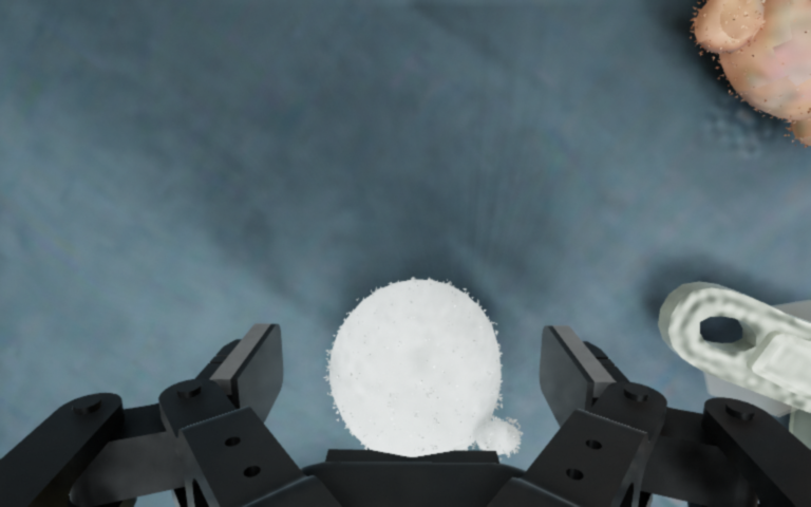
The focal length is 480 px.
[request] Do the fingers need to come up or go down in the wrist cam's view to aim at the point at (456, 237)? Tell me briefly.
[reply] Up, in the camera frame.
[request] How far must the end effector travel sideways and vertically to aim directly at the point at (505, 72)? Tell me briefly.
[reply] Just 32 mm right and 87 mm up.
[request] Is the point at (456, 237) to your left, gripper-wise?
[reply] no
